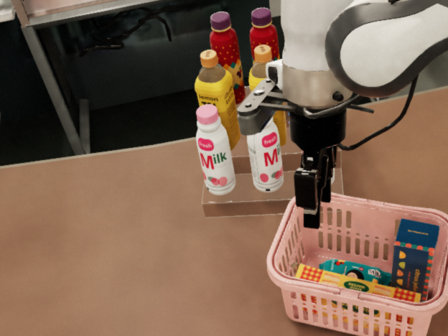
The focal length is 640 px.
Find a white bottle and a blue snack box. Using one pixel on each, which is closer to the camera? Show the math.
White bottle: at (213, 144), depth ≈ 118.4 cm
Blue snack box: at (420, 249), depth ≈ 96.6 cm
Depths: 96.6 < 118.4
Closer: blue snack box
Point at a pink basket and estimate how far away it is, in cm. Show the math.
Position in the image: (372, 222)
Edges: (345, 332), (375, 201)
Size in the image = √((375 - 345)² + (332 - 201)²) = 134 px
Physical size ≈ 22.8 cm
Depth = focal length · physical size / size in the image = 640 · 22.8 / 134 = 108.9 cm
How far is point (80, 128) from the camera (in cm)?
261.0
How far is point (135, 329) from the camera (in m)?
1.136
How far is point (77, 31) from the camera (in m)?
2.531
